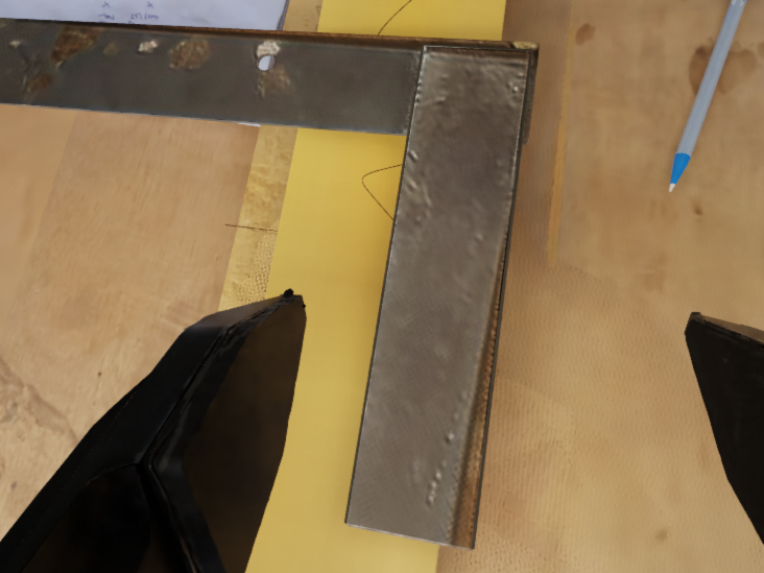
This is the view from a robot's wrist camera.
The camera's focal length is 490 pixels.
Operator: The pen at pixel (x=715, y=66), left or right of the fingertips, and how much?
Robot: Right 0.118 m.
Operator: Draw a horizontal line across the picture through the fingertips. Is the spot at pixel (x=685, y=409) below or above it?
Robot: Below.
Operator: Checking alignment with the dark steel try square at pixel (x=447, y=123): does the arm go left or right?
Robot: Left.
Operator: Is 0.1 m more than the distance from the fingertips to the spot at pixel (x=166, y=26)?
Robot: Nope.
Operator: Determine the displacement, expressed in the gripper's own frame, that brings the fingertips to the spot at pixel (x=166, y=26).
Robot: Left 0.119 m; up 0.048 m; forward 0.117 m.
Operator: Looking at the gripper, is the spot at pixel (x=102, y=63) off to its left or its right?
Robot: Left.
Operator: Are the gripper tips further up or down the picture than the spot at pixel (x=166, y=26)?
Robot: Down.
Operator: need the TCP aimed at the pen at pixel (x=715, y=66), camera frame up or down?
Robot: Up.
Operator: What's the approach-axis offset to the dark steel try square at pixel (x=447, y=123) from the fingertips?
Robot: 0.074 m.
